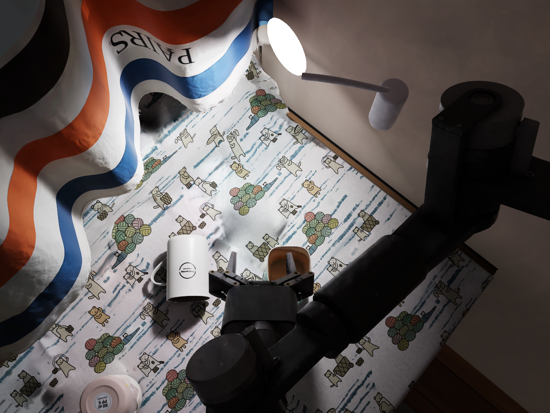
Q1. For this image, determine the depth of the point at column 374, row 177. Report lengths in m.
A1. About 1.059 m

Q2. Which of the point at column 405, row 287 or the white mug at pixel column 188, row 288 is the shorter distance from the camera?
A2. The point at column 405, row 287

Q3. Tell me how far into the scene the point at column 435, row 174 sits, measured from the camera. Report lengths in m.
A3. About 0.498 m

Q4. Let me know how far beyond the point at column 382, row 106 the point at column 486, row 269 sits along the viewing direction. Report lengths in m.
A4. About 0.256 m

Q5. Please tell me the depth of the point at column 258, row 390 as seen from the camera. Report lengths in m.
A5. About 0.412 m

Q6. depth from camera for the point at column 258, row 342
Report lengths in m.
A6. About 0.431 m

